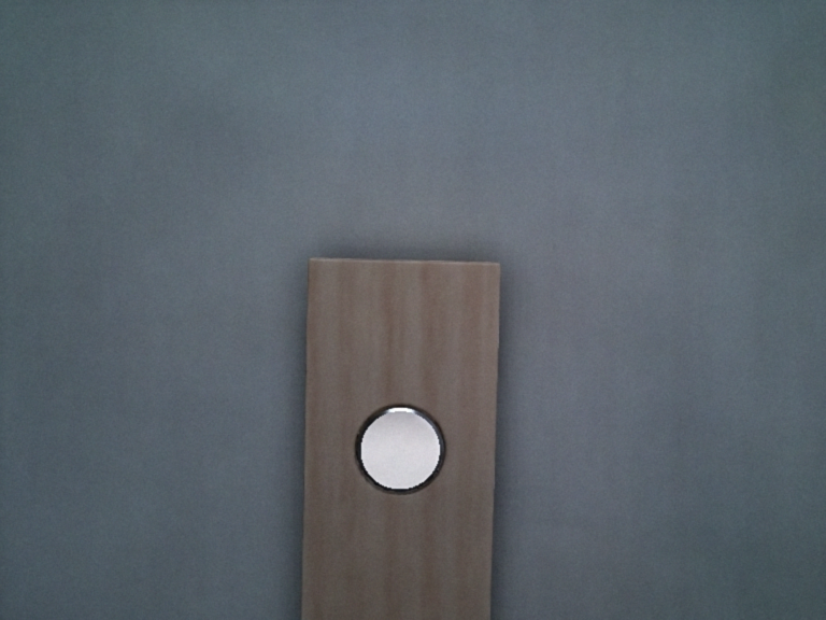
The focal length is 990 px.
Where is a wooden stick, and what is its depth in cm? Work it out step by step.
Position in the image: (367, 455)
Opposite edges: (304, 438), (495, 442)
Span in pixels = √((495 − 304)² + (442 − 438)²) = 191 px
Real span ≈ 1.7 cm
Depth = focal length × real span / span in pixels = 990 × 1.7 / 191 = 8.8 cm
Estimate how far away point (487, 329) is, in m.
0.090
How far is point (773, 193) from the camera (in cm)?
9.8
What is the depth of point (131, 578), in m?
0.097
